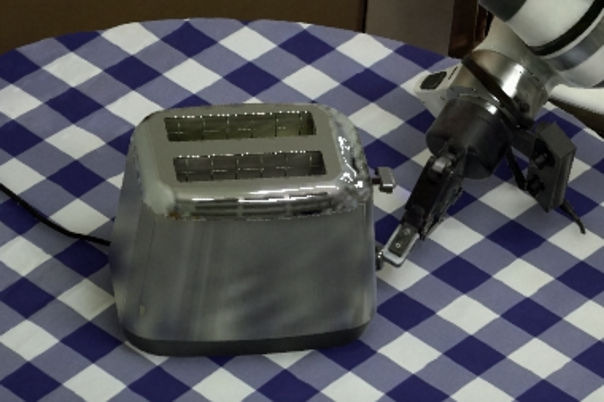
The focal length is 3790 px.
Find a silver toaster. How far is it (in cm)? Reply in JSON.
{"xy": [278, 255], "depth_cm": 344.7}
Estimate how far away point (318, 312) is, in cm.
350.0
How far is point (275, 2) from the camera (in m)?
4.314
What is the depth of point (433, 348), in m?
3.551
